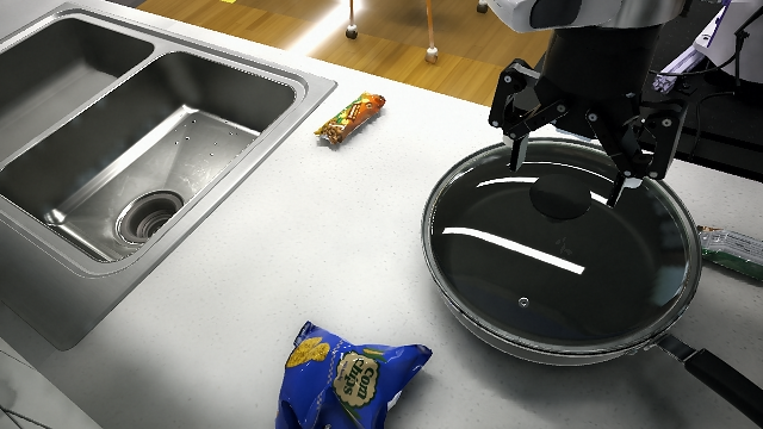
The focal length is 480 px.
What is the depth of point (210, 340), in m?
0.547
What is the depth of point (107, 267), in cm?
63.7
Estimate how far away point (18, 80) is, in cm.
110.1
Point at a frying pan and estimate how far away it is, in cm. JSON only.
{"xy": [721, 374], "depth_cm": 38.4}
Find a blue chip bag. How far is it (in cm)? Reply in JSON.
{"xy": [334, 386], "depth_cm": 43.3}
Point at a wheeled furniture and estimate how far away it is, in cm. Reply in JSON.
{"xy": [433, 50], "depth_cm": 224.9}
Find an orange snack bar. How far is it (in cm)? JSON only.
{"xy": [358, 111], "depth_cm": 73.1}
